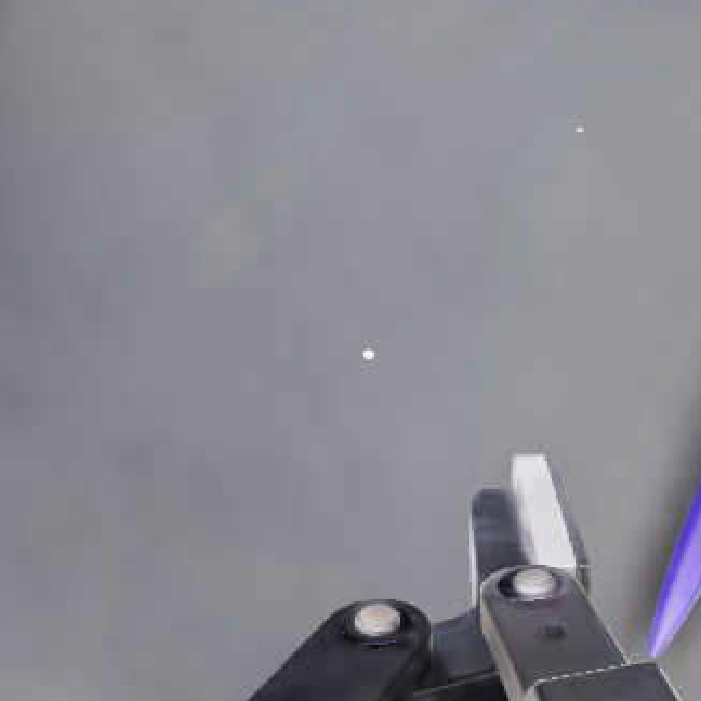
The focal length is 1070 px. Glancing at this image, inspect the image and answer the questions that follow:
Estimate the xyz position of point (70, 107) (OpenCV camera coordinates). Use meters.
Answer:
(-0.057, -0.050, 0.226)

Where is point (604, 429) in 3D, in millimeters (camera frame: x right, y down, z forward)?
(57, 18, 235)

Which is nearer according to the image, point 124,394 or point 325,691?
point 325,691

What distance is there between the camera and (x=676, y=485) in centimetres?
23.7

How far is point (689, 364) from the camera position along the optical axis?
8.96 inches

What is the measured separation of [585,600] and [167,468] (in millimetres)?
148

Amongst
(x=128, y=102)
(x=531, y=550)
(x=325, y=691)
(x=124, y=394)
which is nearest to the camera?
(x=325, y=691)

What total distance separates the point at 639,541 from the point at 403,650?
144mm

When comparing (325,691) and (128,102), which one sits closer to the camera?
(325,691)

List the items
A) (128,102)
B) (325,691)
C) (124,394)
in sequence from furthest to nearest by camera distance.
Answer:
(124,394)
(128,102)
(325,691)

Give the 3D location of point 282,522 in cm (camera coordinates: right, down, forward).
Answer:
(-1.5, 3.9, 25.2)

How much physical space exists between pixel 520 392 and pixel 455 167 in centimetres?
5.2

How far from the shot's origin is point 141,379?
0.801 feet

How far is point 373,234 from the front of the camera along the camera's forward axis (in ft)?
0.744

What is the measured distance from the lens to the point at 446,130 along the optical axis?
0.218m

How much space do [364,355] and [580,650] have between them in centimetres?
13.1

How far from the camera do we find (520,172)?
21.8 cm

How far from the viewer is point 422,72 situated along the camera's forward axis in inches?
8.44

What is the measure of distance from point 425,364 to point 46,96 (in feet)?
0.314

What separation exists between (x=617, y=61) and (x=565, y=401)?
0.243ft

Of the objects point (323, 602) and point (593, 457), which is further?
point (323, 602)

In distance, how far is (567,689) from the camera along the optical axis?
9.6 centimetres

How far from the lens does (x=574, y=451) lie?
23.7cm
